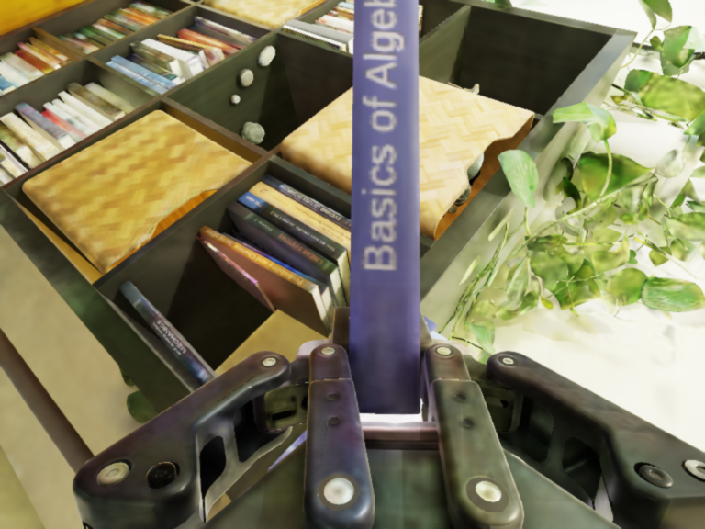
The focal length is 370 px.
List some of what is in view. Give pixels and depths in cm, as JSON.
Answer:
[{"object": "dark book", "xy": [305, 261], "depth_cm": 56.8}, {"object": "green trailing plant", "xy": [641, 162], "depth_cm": 70.2}, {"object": "purple-blue book", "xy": [394, 143], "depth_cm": 13.4}]

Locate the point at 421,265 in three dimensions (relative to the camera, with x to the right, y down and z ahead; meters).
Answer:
(0.093, 0.002, 0.499)

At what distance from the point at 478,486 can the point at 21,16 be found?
5.369 ft

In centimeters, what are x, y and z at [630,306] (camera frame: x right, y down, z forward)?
(65.1, 9.8, 86.9)

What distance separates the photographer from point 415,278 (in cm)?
13.0

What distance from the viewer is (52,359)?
3.043ft

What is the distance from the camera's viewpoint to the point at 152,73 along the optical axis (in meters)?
0.929

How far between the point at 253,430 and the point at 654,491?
101 millimetres

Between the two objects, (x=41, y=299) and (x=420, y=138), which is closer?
(x=420, y=138)

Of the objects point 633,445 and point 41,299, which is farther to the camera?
point 41,299

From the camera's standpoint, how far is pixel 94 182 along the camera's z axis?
2.196ft

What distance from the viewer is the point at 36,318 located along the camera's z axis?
100.3 cm

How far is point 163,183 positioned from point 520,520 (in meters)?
0.721

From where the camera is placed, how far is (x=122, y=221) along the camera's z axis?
605mm

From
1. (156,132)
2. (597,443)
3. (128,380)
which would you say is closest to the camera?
(597,443)

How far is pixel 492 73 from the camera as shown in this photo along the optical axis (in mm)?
1013

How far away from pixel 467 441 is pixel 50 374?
1.147 metres

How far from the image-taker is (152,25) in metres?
1.033
